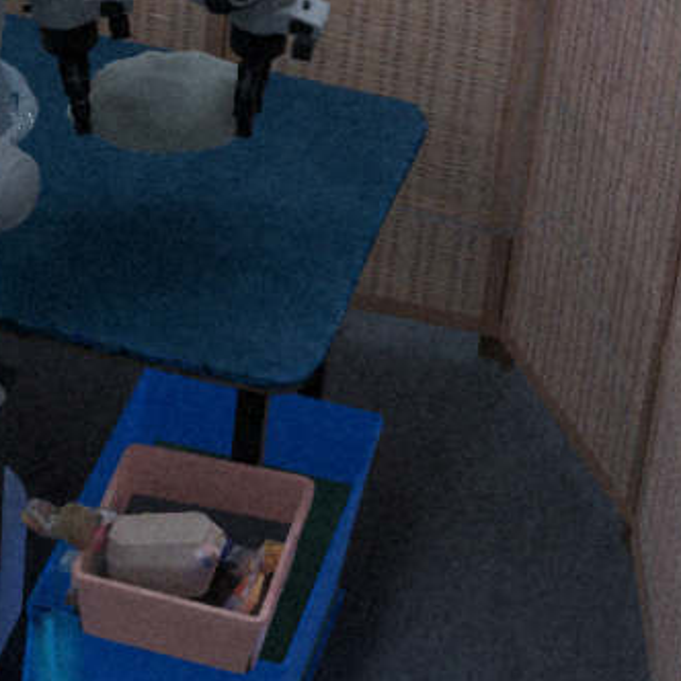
Prompt: Find the distance between pixel (206, 154) and the camera. In feet, please.
Response: 14 feet

Prompt: How far is pixel (355, 195) from where the picture was taken (feet)?
Response: 14 feet

Prompt: If I'm looking through this camera, how far away is pixel (337, 343) (feet)?
Response: 17 feet

Prompt: what is distance between pixel (495, 679) and pixel (206, 154)
In feet, please.
Response: 3 feet

Prompt: Give the depth of pixel (171, 115) relative to the camera. In feet, please.
Response: 13 feet

Prompt: What is the depth value of pixel (390, 519) (feet)?
Response: 16 feet

Prompt: From the camera, how far is pixel (495, 679) (feet)?
Response: 15 feet

Prompt: What's the range from the camera to pixel (253, 341) (feet)?
Response: 13 feet

